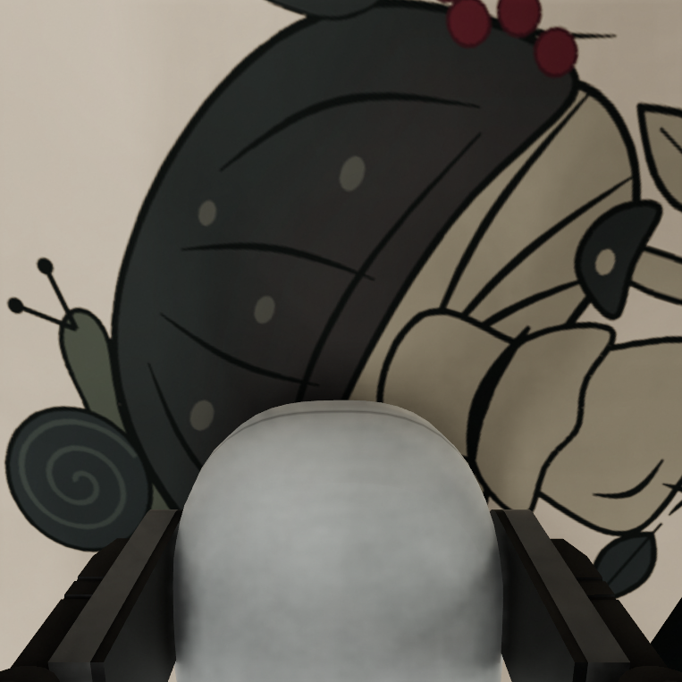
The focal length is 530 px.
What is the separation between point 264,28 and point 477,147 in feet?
0.16

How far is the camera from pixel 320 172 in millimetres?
110

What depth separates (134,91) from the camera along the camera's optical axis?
106 mm

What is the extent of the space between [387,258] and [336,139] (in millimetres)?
27

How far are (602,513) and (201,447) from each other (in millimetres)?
102

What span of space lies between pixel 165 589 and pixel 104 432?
0.06m

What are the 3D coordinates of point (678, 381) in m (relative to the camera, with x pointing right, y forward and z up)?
(0.079, 0.124, -0.009)

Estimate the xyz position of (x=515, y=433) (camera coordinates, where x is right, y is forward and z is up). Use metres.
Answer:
(0.042, 0.129, -0.022)

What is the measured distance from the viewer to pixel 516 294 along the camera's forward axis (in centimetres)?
11.8

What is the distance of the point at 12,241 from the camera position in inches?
4.54

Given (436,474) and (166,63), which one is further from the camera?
(166,63)

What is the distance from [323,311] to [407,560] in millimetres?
59

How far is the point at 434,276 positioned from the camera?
0.12 metres

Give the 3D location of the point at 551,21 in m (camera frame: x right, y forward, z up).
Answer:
(0.040, 0.101, 0.061)

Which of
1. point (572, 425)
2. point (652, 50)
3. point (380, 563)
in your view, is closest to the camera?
point (380, 563)

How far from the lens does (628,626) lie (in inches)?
2.91

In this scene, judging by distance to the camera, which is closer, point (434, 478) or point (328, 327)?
point (434, 478)

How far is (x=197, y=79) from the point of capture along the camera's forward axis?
0.10 metres

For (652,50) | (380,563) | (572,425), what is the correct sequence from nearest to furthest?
(380,563), (652,50), (572,425)

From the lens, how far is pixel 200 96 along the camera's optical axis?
10.6 cm

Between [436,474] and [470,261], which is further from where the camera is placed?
[470,261]

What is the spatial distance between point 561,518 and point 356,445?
8.2cm

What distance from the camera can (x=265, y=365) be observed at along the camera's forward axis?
124mm
